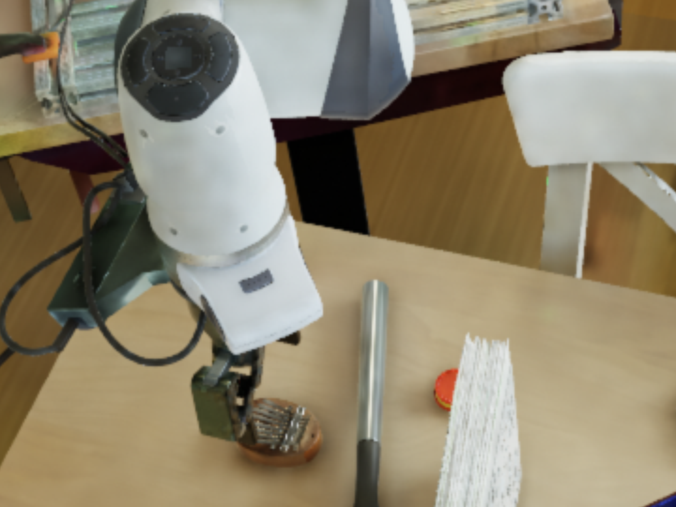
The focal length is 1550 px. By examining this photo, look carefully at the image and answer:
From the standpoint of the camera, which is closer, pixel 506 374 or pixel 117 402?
pixel 506 374

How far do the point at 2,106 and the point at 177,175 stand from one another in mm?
640

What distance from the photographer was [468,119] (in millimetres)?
2411

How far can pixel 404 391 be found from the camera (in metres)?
1.23

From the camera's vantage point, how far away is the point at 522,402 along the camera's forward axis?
1.21 meters

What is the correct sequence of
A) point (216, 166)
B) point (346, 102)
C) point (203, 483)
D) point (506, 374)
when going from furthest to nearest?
point (203, 483)
point (506, 374)
point (346, 102)
point (216, 166)

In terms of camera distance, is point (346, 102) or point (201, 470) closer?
point (346, 102)

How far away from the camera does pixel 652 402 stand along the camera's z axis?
1197 mm

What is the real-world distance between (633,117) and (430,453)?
309 millimetres

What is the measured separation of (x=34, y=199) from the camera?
240.1 cm

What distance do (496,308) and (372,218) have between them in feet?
3.44

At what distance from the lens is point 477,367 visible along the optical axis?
1.03 meters

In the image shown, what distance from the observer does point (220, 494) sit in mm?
1187

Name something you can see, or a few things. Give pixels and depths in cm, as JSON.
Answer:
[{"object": "chair", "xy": [631, 117], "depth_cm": 121.9}]

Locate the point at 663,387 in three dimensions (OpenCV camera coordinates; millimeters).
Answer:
(254, 105, 1204)

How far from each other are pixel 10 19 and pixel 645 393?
29.88 inches

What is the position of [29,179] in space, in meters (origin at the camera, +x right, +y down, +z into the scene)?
(-0.481, -0.116, 2.428)

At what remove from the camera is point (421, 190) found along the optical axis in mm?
2331
